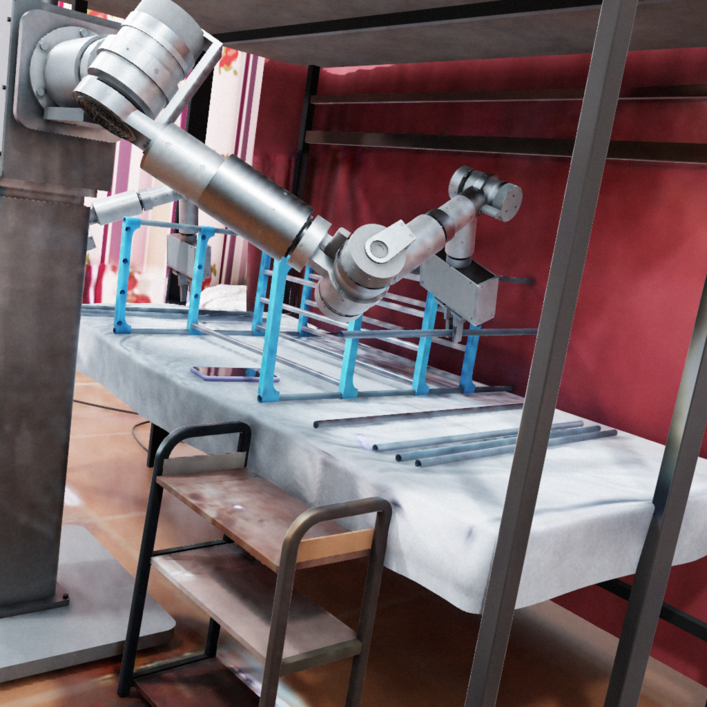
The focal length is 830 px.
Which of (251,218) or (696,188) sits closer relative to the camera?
(251,218)

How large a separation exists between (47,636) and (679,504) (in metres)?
1.02

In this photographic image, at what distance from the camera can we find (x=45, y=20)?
1167mm

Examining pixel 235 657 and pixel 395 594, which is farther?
pixel 395 594

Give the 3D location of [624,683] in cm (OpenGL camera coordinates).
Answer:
(39.0, -47.4, -119.8)

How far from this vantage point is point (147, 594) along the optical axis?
61.53 inches

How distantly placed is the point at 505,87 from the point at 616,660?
1.26m

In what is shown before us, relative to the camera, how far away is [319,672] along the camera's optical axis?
4.764 feet

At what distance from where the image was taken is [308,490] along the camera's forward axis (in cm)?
123.8

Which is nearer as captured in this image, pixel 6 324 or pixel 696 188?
pixel 6 324

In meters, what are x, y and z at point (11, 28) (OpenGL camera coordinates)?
(-0.484, 0.459, -1.177)

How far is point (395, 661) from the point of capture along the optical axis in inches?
60.05

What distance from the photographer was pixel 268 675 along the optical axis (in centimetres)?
102.2

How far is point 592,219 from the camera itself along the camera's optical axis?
2.958 ft

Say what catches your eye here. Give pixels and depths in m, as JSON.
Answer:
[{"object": "grey metal rod", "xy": [334, 422], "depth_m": 1.328}, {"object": "phone", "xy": [226, 376], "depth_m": 1.541}]

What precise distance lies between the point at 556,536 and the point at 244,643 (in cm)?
42.3

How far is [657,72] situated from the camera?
1.61 meters

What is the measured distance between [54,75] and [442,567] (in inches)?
32.79
